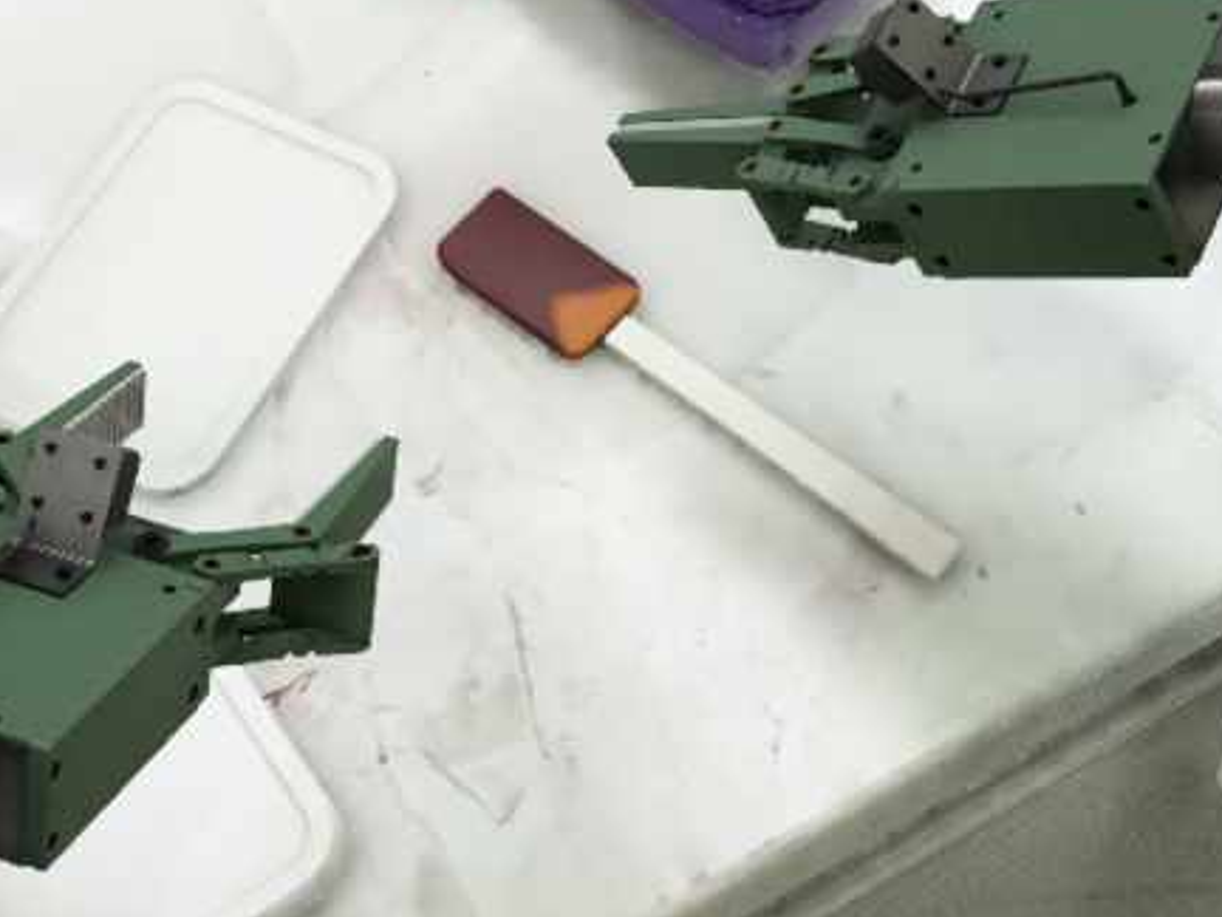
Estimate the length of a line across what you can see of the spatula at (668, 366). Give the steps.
True span ≈ 25.3 cm
Edge pixels: (458, 222), (952, 560)
Apparent span = √((952 - 458)² + (560 - 222)²) = 599 px
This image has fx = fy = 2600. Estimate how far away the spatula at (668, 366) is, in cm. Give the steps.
Depth = focal length · true span / apparent span = 2600 · 25.3 / 599 = 109.8 cm
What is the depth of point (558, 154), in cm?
111.5
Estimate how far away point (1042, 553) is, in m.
0.992
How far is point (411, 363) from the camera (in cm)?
106.7
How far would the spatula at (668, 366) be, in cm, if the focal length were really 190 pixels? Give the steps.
Depth = focal length · true span / apparent span = 190 · 25.3 / 599 = 8.0 cm
